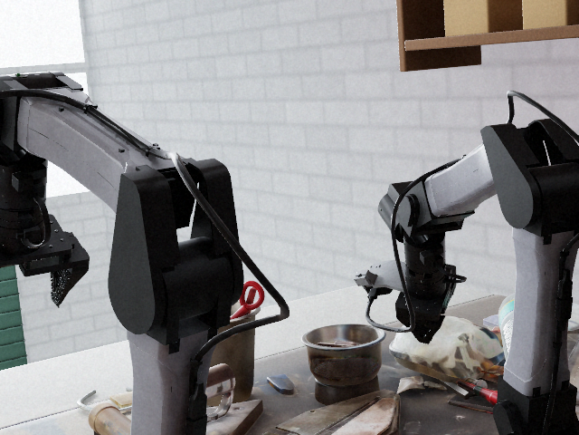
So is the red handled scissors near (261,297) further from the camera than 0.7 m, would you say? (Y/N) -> Y
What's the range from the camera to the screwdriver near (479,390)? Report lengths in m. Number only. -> 1.47
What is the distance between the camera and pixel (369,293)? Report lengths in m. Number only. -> 1.38
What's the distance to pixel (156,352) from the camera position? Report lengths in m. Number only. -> 0.74
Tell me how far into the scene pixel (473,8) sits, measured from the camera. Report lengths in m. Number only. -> 2.13
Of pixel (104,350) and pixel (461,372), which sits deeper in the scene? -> pixel (104,350)
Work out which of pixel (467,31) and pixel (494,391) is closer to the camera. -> pixel (494,391)
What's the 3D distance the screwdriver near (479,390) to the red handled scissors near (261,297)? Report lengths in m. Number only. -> 0.37
